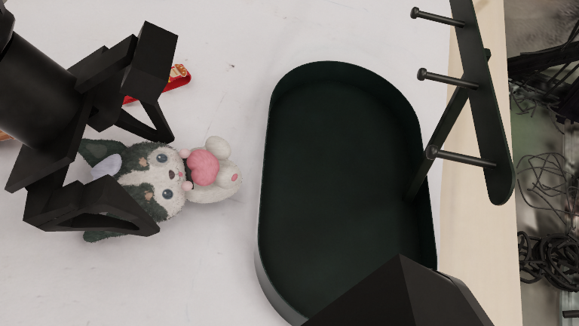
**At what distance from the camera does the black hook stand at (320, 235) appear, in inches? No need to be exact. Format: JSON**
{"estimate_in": 18}

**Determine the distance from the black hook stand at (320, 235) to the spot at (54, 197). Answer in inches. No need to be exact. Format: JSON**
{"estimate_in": 9}

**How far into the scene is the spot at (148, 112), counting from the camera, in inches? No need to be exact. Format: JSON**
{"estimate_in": 17}

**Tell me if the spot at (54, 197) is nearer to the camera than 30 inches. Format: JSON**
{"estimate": true}

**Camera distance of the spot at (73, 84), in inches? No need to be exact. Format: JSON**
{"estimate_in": 14}

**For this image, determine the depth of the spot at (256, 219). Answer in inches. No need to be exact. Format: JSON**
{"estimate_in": 18}

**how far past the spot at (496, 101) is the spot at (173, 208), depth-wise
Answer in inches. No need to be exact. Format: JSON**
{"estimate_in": 4}

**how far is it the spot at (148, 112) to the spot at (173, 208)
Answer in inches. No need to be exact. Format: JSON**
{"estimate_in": 3}

